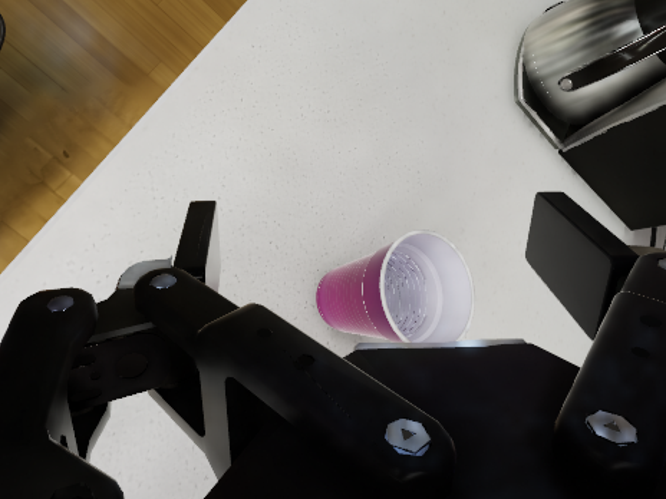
**In the direction the gripper is pointing, how far off is the purple plastic cup seen at 404,280?**
27.8 centimeters

**In the direction the gripper is pointing, how far off is the spot at 227,200?**
30.7 centimeters

**In the direction the gripper is pointing, how far off is the spot at 111,191?**
27.0 centimeters

**On which side, left or right, of the fingers is the purple plastic cup seen at 404,280?**
right

